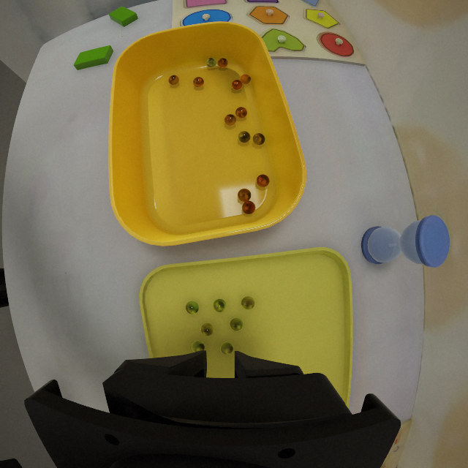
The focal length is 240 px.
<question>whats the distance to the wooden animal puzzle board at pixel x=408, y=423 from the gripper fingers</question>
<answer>Distance from the fingertips to the wooden animal puzzle board at pixel x=408, y=423: 0.354 meters.</answer>
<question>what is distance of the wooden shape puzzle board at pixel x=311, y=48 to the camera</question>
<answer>Measured from the camera, the wooden shape puzzle board at pixel x=311, y=48 is 0.245 meters away.</answer>
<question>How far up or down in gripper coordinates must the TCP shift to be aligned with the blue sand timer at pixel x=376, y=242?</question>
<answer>The up/down move of the end effector in its own frame that lines it up with the blue sand timer at pixel x=376, y=242 is 0.074 meters up.</answer>
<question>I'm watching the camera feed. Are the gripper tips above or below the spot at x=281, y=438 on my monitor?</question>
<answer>In the camera image, the gripper tips are above the spot at x=281, y=438.</answer>
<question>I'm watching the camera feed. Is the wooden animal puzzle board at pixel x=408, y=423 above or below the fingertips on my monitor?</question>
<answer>In the image, the wooden animal puzzle board at pixel x=408, y=423 is below the fingertips.</answer>
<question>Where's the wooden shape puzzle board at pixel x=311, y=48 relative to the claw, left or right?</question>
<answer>To center on the wooden shape puzzle board at pixel x=311, y=48, the arm must translate right.</answer>
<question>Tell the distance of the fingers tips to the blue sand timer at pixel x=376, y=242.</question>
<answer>The blue sand timer is located 0.180 meters from the end effector's fingertips.</answer>
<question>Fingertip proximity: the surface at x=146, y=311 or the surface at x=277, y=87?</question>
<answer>Of the surface at x=146, y=311 and the surface at x=277, y=87, the fingers are closer to the surface at x=146, y=311.</answer>
